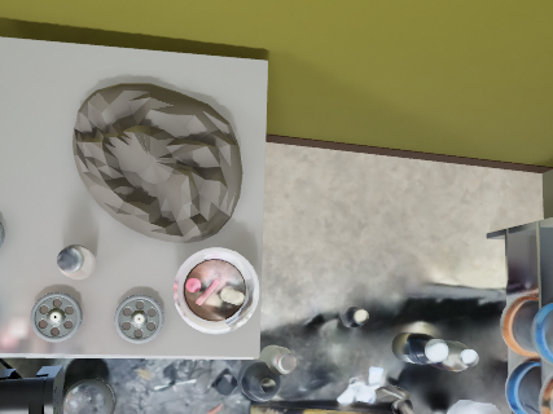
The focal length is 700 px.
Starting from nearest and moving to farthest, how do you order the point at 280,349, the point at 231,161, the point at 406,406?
1. the point at 231,161
2. the point at 280,349
3. the point at 406,406

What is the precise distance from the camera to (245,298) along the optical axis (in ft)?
2.680

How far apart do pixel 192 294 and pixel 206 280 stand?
0.074 feet

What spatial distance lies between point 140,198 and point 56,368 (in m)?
0.285

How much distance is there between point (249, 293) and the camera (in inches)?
31.71

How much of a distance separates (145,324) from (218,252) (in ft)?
0.378

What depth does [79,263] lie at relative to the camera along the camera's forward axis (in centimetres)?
72.0

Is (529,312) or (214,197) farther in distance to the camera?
(529,312)

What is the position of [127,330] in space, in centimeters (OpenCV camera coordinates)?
(-16.7, 13.8, 79.0)

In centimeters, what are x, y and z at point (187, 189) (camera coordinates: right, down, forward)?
(-9.9, -1.9, 78.2)

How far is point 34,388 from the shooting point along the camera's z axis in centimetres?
85.0

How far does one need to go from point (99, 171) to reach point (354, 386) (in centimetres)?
73.3

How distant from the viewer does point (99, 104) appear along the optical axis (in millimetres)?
805

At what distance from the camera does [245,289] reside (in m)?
0.809

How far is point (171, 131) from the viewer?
81.9 cm

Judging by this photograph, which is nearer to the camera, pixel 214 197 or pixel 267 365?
pixel 214 197

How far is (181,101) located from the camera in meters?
0.829
